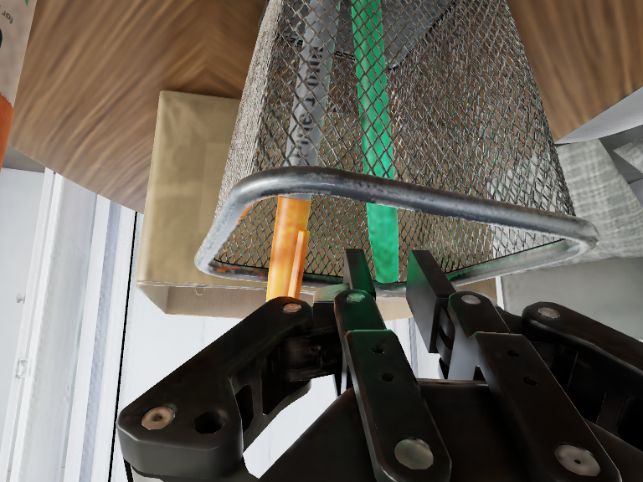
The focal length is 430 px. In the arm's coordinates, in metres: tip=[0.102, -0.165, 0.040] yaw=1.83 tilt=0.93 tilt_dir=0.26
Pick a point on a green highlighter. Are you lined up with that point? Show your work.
Green highlighter: pixel (384, 239)
Spot straight below the gripper: (383, 236)
Gap right in the picture: about 0.000 m
Gap up in the picture: about -0.001 m
Picture right, in the arm's axes = (cos(yaw), sin(yaw)) = (cos(1.83), sin(1.83)) = (-0.256, 0.967)
Picture up, in the arm's axes = (-sin(yaw), cos(yaw)) = (-0.967, -0.256)
Move = gap right * picture right + gap up * picture up = 0.000 * (-0.256, 0.967) + (-0.001) * (-0.967, -0.256) = (0.001, 0.000) m
New position = tip + move = (0.102, -0.165) + (0.001, 0.000) = (0.103, -0.165) m
Length of the move = sqrt(0.001^2 + 0.000^2) = 0.001 m
Lined up (within 0.02 m)? 0.001 < 0.02, so yes
